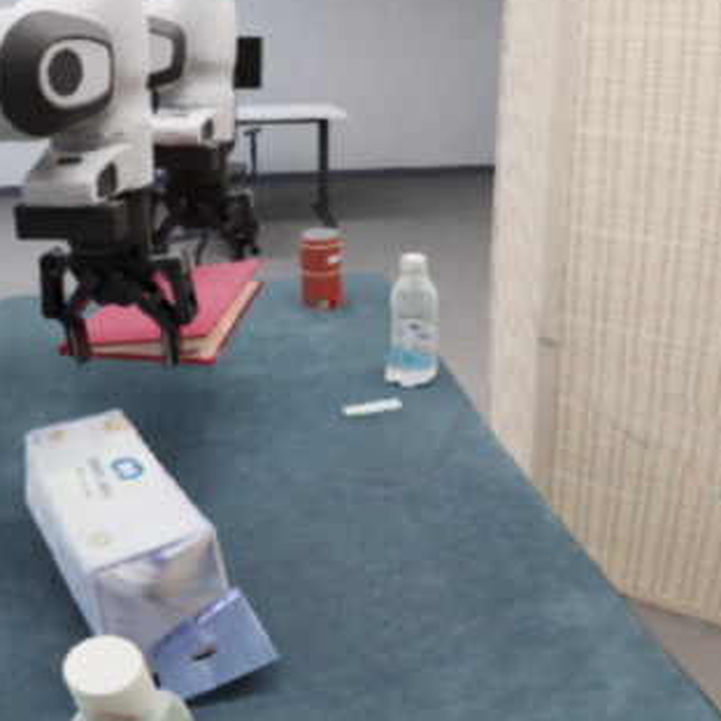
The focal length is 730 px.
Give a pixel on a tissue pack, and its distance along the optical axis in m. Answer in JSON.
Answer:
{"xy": [143, 540], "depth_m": 0.470}

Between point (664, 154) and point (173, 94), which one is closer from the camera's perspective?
point (173, 94)

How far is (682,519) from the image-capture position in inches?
52.24

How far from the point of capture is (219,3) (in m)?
0.729

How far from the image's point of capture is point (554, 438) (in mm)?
1466

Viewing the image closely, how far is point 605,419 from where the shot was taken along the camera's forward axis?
1.365 meters

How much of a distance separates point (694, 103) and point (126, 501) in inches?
39.92

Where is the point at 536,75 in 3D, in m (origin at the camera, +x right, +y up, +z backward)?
(0.338, 0.563, -1.333)

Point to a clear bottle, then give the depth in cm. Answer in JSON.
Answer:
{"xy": [412, 357], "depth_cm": 89.0}

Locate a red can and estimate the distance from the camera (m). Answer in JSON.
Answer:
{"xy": [312, 282], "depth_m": 1.140}

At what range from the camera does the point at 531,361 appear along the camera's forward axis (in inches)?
59.41

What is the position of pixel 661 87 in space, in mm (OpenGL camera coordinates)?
(487, 444, -1057)

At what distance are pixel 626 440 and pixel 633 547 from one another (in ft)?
0.857

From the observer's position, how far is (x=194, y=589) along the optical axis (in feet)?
1.598

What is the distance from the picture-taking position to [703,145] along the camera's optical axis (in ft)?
3.430

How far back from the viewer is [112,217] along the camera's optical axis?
0.512 meters

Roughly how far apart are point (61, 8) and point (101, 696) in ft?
1.399

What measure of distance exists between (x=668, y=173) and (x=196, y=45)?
2.608ft

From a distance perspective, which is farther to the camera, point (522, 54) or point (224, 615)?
point (522, 54)
